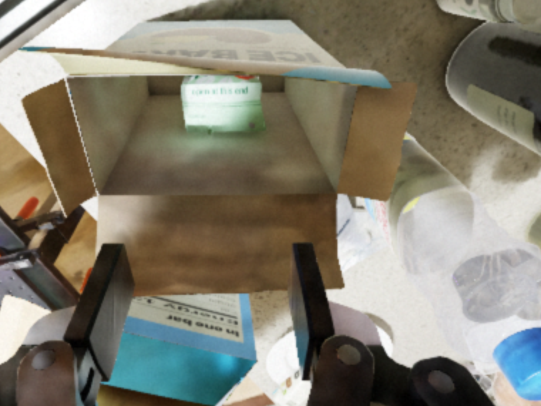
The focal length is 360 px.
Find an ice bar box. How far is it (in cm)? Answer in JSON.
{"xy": [227, 231], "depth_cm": 20.1}
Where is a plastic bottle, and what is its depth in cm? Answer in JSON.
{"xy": [457, 272], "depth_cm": 24.5}
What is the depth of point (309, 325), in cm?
9.3
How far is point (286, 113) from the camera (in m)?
0.326
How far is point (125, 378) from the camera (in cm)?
28.2
